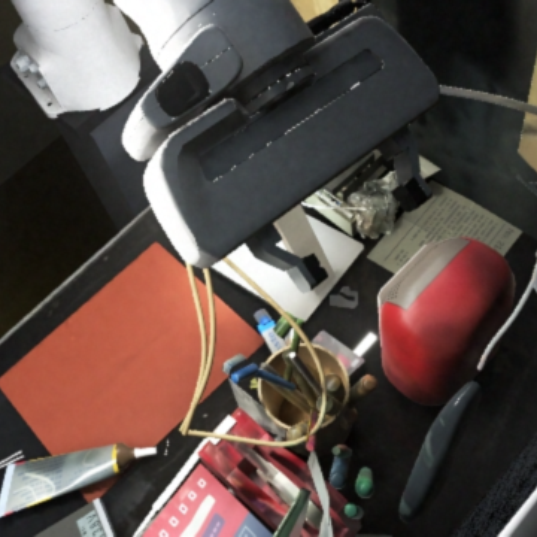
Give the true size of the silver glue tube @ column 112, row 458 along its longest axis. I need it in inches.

6.0 in.

